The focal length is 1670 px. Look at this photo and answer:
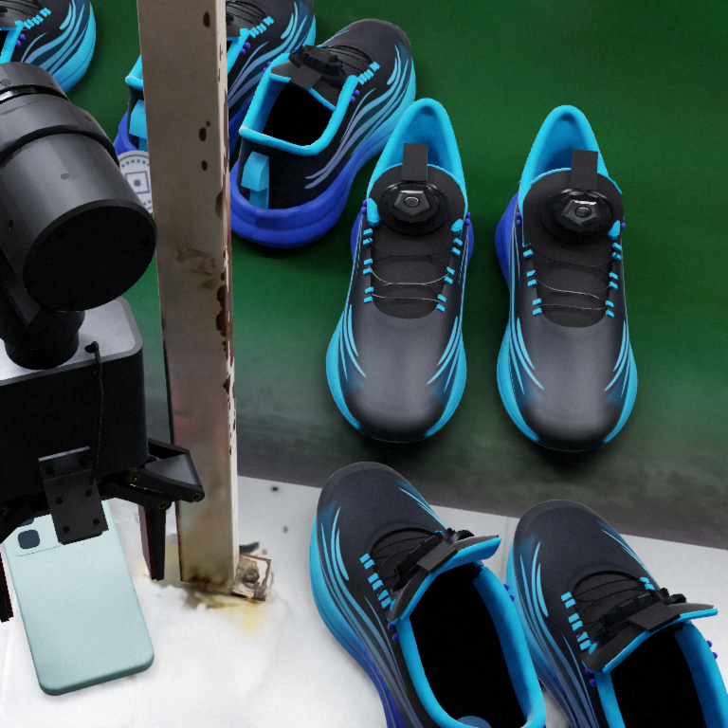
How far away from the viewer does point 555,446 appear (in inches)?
46.03

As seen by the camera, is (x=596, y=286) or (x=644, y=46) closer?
(x=596, y=286)

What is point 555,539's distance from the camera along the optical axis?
1.089 metres

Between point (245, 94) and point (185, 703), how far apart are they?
0.537m

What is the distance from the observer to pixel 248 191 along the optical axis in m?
1.296

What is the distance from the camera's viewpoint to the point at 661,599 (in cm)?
96.9

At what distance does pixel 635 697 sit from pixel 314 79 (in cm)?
53.2

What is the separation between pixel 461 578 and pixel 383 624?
0.320ft

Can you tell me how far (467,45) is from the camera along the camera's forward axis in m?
1.498

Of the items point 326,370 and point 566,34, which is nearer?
point 326,370

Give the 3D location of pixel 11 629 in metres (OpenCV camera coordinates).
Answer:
(-0.229, 0.173, 1.090)

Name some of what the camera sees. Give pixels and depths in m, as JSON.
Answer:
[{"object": "shoe", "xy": [449, 630], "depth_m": 1.072}]

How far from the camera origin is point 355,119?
1322 millimetres

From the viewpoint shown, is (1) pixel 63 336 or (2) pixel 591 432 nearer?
(1) pixel 63 336

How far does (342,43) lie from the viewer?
4.573 feet

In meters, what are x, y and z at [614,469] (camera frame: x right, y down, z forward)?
(0.179, 0.075, 1.194)

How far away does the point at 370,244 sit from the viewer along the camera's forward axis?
1.212 metres

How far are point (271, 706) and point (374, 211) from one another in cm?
36.8
